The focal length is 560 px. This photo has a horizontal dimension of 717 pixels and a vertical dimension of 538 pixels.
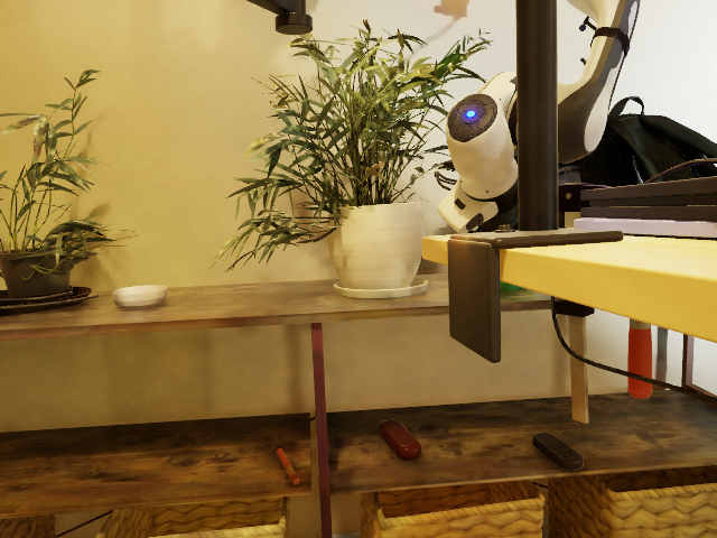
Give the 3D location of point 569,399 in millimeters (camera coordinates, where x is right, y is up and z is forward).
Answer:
(488, -302, 1293)

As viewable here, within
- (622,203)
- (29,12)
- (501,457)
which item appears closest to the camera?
(622,203)

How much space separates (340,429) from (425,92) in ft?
2.263

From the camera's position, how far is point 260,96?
1195 millimetres

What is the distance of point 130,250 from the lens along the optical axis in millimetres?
1207

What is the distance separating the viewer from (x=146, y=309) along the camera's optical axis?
958 mm

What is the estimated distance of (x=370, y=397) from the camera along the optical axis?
51.13 inches

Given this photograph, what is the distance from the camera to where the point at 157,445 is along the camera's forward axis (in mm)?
1110

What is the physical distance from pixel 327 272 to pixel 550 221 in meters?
0.886

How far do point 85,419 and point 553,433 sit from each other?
1.004 meters

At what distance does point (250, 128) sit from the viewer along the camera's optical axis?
1200mm

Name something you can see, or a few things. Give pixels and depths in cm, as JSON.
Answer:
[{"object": "glasses case", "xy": [393, 430], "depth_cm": 108.8}, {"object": "black elongated block", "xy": [567, 454], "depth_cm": 98.6}, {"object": "dark dish", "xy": [11, 303], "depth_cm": 97.9}, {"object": "pot saucer", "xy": [416, 284], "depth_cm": 106.7}, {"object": "small white bowl", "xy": [152, 296], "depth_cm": 96.2}, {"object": "green potted plant", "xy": [364, 249], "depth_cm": 94.1}]

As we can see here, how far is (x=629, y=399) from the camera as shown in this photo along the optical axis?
4.203 ft

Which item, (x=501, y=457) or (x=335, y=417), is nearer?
(x=501, y=457)

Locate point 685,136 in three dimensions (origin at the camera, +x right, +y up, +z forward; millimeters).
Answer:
(669, 272, 1147)

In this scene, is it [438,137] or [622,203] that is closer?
[622,203]

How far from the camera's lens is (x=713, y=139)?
4.283 ft

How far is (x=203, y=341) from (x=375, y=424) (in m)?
0.422
